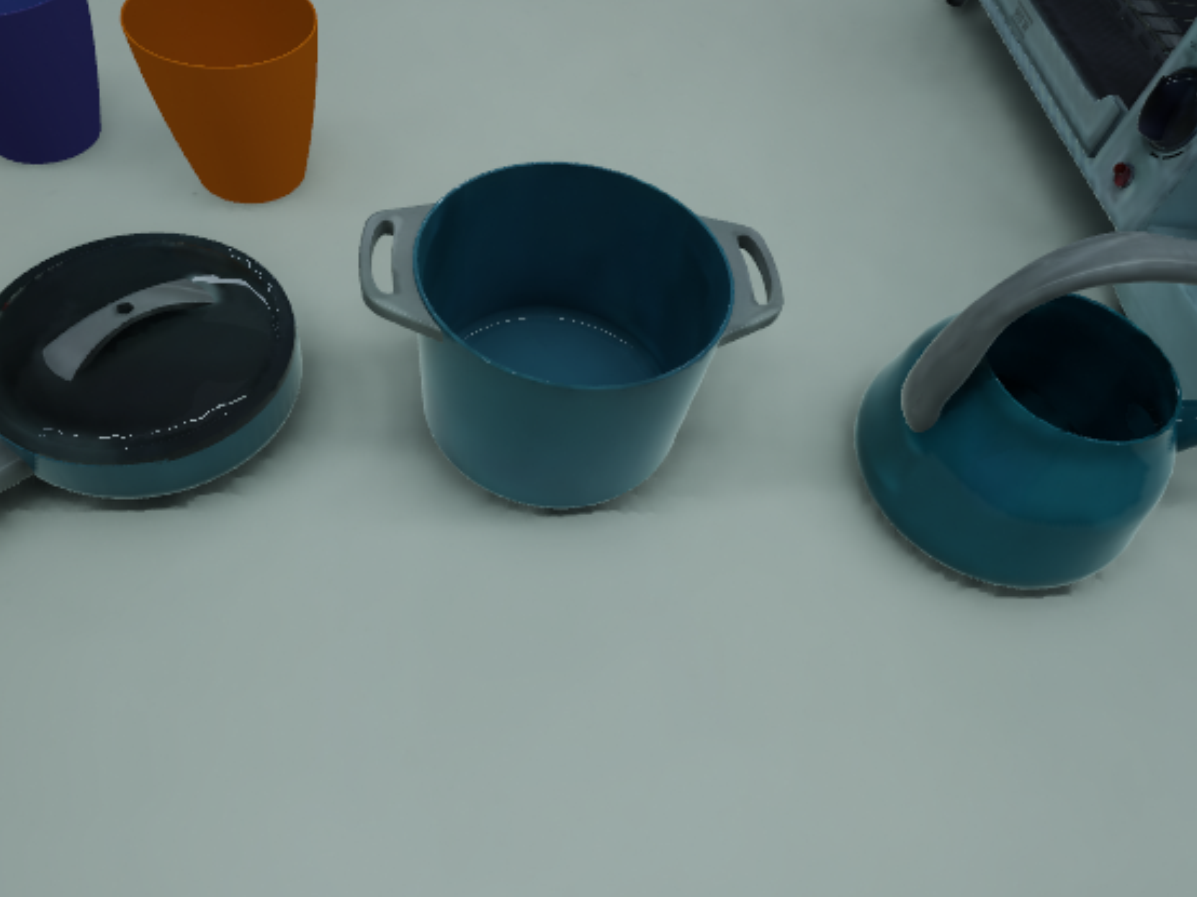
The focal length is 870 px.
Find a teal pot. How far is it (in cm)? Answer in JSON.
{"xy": [513, 336], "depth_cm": 38.9}
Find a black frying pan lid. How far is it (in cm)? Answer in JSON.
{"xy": [223, 325], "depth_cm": 32.3}
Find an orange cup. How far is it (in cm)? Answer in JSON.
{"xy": [247, 113], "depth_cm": 36.7}
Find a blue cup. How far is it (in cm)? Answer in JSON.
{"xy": [29, 70], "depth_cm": 37.0}
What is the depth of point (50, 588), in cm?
29.6
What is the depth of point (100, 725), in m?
0.273
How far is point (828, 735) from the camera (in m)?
0.303
